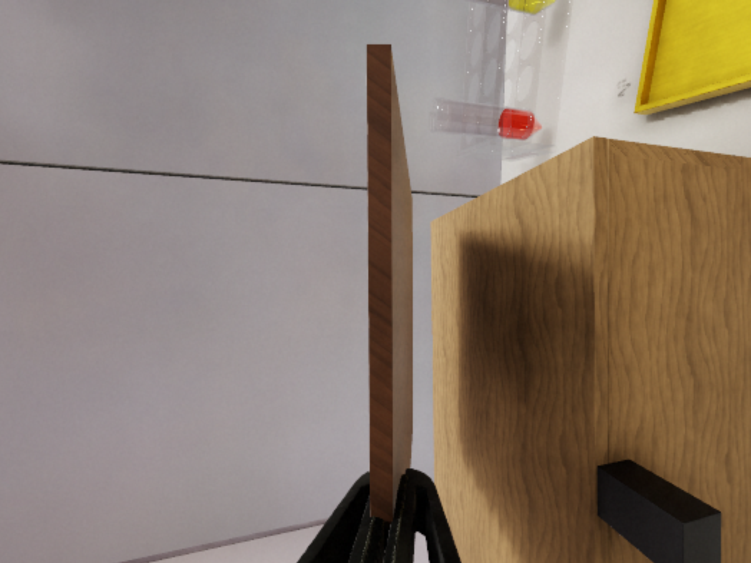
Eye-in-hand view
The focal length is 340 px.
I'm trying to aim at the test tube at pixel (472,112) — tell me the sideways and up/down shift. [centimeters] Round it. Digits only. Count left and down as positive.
(-5, -20)
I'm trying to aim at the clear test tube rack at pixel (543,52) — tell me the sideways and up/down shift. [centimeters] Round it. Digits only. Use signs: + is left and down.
(-13, -28)
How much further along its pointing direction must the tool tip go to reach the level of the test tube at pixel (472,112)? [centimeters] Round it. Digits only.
22
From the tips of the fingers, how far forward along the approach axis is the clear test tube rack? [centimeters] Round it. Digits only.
26
